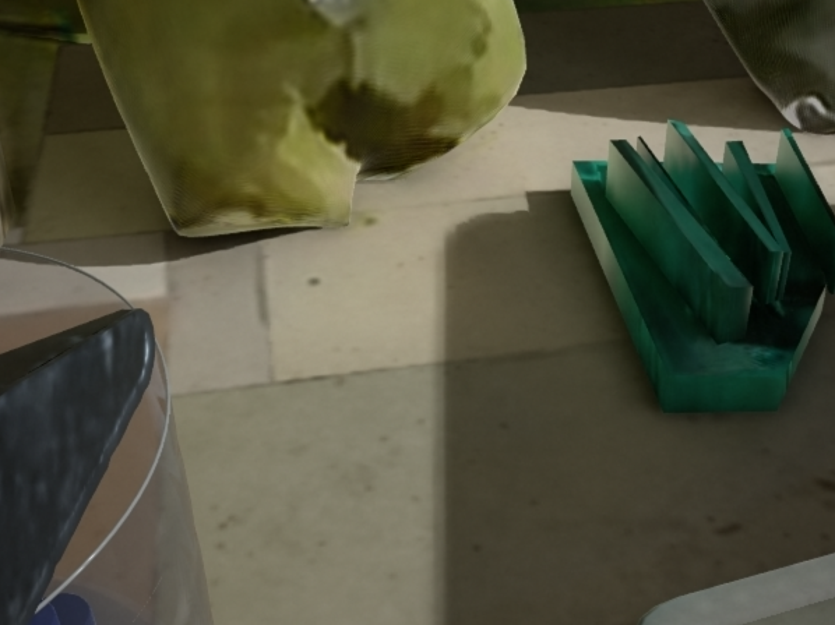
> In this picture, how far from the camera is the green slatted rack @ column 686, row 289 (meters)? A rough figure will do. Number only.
0.72
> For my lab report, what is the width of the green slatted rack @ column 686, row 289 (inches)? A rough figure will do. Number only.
6
